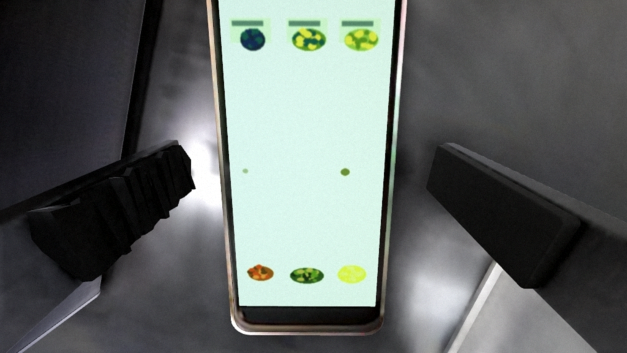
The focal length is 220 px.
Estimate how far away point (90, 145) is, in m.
0.084
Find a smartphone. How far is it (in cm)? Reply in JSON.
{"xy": [326, 182], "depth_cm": 9.4}
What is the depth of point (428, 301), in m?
0.117
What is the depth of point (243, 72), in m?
0.086
